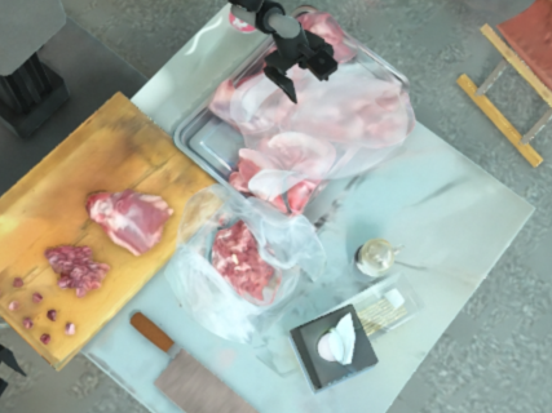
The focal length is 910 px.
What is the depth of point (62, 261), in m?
1.72
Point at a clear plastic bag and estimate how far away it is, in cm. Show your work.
Pixel: (195, 283)
Opposite edges: (175, 242), (307, 293)
Apparent size = sqrt((307 - 175)^2 + (293 - 242)^2) = 142 px
Real size ≈ 27.5 cm
Distance = focal length * real size / apparent size = 910 * 27.5 / 142 = 176.2 cm
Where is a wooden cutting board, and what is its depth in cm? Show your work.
Pixel: (120, 140)
Opposite edges: (24, 175), (140, 288)
Apparent size = sqrt((140 - 24)^2 + (288 - 175)^2) = 162 px
Real size ≈ 32.9 cm
Distance = focal length * real size / apparent size = 910 * 32.9 / 162 = 184.8 cm
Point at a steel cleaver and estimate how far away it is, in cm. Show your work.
Pixel: (182, 390)
Opposite edges: (168, 398), (198, 362)
Apparent size = sqrt((198 - 168)^2 + (398 - 362)^2) = 47 px
Real size ≈ 8.5 cm
Distance = focal length * real size / apparent size = 910 * 8.5 / 47 = 164.6 cm
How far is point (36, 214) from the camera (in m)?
1.77
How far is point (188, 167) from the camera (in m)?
1.82
